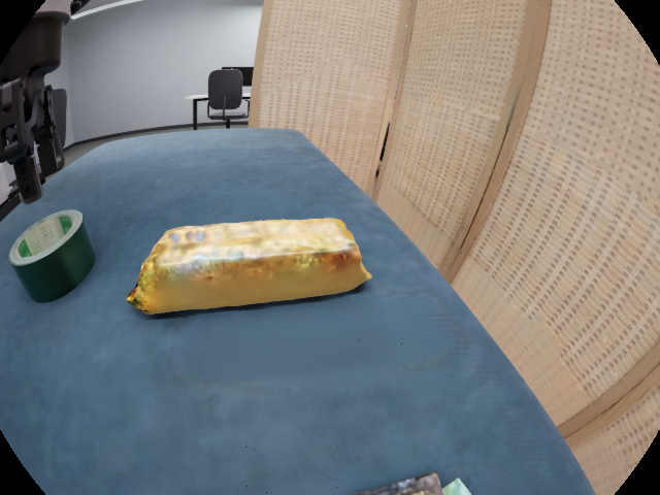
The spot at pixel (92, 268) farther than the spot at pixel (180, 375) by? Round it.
2 inches

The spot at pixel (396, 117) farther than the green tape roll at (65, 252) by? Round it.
26 inches

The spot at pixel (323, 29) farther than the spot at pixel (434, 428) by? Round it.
20 inches

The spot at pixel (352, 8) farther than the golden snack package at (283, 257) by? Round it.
17 inches

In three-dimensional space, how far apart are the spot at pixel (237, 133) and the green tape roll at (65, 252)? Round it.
26 inches

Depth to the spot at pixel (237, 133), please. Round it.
27 inches

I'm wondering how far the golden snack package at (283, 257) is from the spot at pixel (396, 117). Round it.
33 inches

